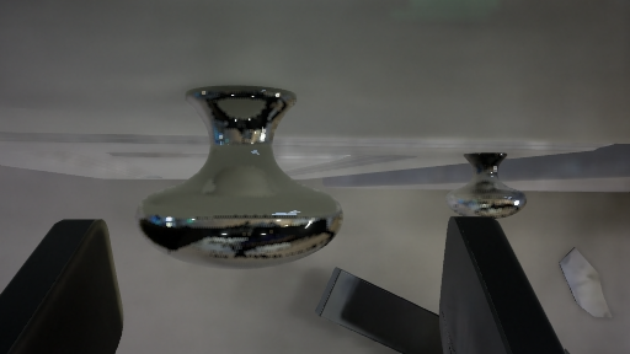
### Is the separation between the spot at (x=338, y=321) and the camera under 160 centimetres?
yes

